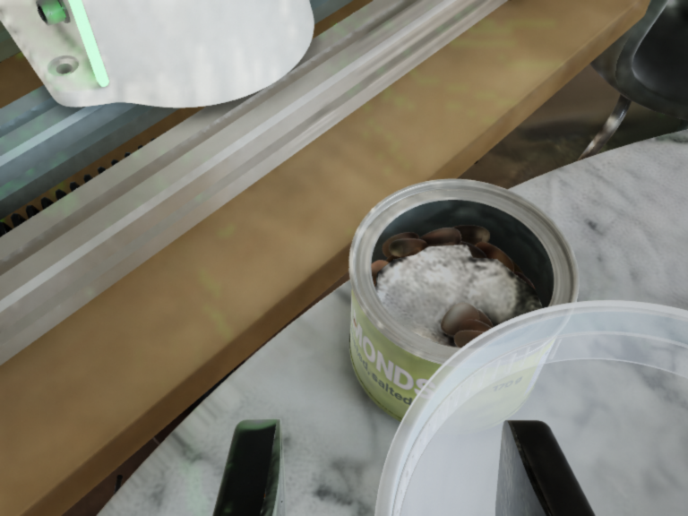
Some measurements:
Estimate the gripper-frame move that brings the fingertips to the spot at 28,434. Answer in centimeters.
Left 15.0 cm; down 11.8 cm; forward 18.1 cm

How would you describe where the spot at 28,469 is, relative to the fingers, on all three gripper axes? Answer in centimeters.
Left 14.6 cm; down 12.7 cm; forward 16.7 cm

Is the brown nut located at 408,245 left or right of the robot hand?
Right

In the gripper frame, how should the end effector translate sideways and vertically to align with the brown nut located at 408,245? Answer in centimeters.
Right 1.8 cm; down 2.8 cm

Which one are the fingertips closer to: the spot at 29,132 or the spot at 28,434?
The spot at 28,434

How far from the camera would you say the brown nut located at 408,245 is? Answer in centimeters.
Approximately 30.0 cm

